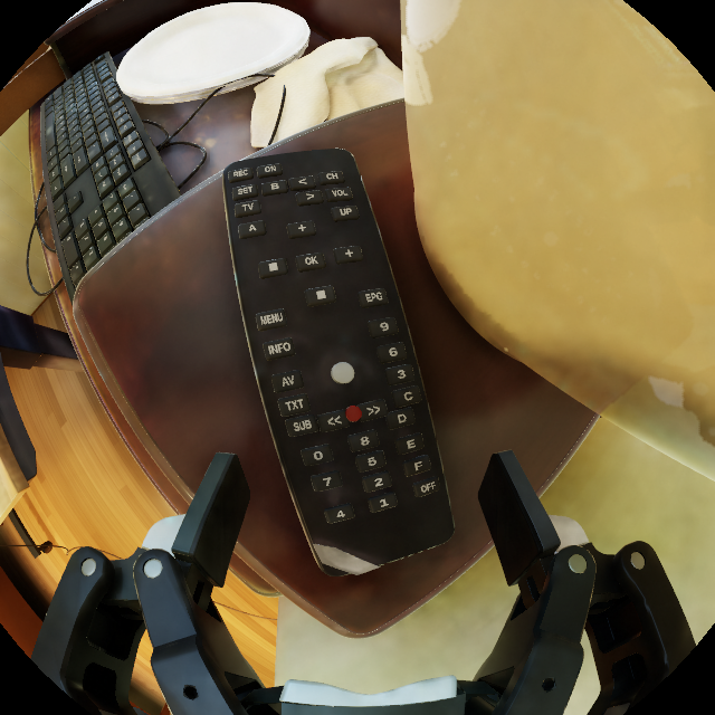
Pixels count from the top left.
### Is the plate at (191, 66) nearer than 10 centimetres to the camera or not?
no

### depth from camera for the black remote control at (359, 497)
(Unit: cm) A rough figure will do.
9 centimetres

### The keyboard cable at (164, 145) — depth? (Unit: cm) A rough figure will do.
22 centimetres

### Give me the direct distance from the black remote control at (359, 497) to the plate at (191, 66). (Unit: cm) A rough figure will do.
46 centimetres

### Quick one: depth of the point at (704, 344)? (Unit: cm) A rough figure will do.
2 centimetres

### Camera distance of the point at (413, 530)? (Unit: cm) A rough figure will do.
10 centimetres

